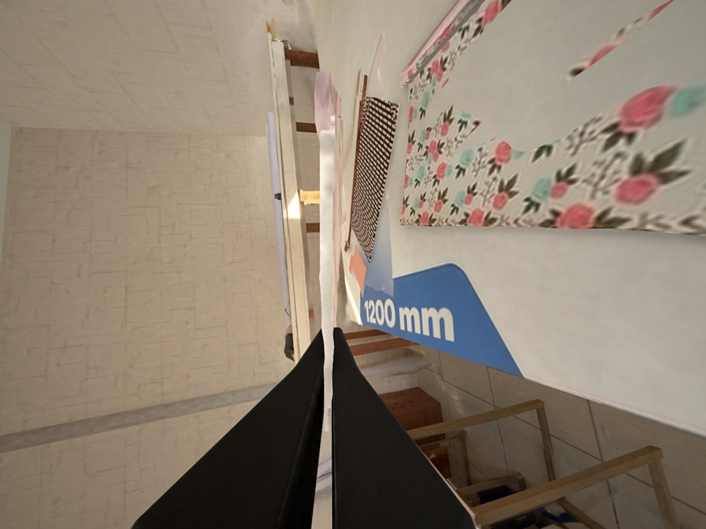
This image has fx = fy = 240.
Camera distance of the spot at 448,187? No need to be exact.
16 centimeters
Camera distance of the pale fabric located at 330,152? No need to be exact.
4 centimeters
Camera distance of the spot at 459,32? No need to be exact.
14 centimeters
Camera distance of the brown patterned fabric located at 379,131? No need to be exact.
26 centimeters
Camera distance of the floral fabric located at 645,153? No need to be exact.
7 centimeters
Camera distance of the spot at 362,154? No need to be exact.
33 centimeters
